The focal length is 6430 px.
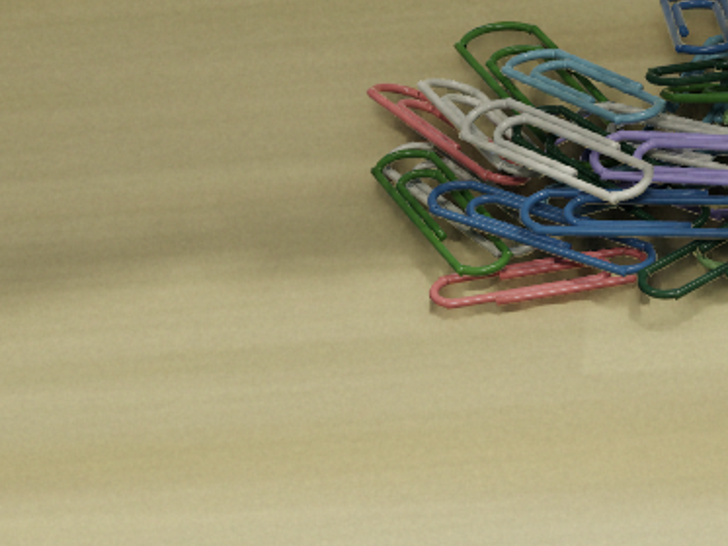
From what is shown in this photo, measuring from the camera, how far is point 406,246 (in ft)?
2.808

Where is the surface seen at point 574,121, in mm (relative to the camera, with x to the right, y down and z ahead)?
(28, -20, 859)

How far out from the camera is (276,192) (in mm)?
872

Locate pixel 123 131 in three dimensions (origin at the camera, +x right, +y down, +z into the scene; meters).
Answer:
(-0.033, -0.020, 0.891)

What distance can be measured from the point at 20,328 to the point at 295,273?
3.7 cm

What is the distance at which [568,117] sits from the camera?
0.860 m

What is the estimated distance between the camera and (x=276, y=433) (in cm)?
82.3

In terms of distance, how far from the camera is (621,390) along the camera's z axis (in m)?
0.820

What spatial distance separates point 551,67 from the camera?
0.875 m

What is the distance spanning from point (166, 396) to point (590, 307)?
5.6 cm

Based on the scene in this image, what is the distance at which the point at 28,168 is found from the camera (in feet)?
2.907

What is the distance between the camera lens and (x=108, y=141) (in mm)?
889

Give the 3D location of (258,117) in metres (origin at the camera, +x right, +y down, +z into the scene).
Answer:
(-0.015, -0.021, 0.889)

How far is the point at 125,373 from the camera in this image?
0.839 m
